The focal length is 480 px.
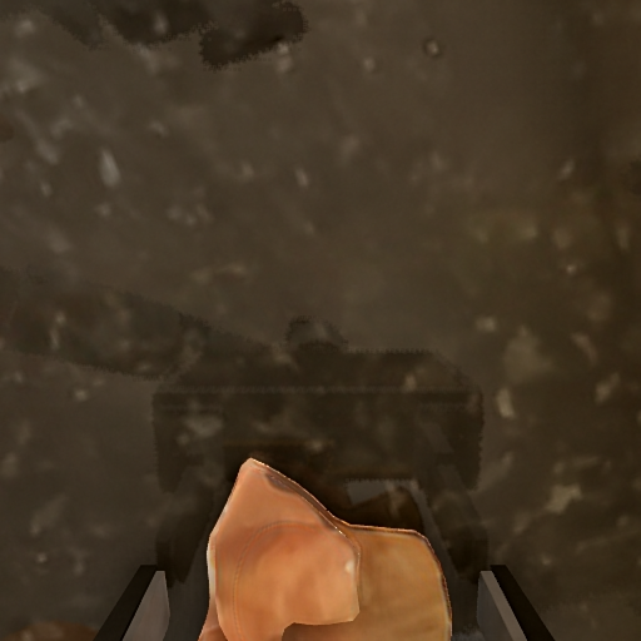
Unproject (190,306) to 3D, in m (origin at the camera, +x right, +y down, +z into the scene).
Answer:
(-0.031, -0.003, 0.116)

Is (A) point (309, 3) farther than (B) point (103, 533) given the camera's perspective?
No

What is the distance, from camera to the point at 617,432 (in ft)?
0.400

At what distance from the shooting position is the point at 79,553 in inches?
4.99

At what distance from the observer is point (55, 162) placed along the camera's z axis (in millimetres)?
110

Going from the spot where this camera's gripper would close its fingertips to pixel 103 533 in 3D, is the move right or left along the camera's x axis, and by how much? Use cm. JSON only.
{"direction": "left", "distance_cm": 5.8}

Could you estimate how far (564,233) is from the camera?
4.46 inches

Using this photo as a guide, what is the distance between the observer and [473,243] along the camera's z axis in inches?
4.47

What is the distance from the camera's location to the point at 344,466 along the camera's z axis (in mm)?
123

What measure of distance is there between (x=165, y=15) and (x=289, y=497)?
113 mm

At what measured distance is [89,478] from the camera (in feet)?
0.404

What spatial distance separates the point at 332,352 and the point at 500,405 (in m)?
0.045

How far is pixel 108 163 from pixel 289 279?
0.049 m

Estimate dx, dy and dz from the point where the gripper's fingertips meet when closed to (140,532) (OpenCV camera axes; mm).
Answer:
(-48, -14, 4)

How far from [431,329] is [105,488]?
93mm

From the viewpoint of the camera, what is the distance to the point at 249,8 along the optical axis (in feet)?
0.343

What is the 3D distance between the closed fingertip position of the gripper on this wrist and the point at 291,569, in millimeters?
16

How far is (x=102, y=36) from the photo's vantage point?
0.346 ft

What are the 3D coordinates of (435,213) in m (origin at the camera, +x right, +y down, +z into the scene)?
(0.027, -0.025, 0.112)

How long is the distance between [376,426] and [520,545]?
51mm

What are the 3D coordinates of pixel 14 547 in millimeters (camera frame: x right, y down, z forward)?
(-81, 60, 126)

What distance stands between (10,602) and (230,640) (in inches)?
2.57
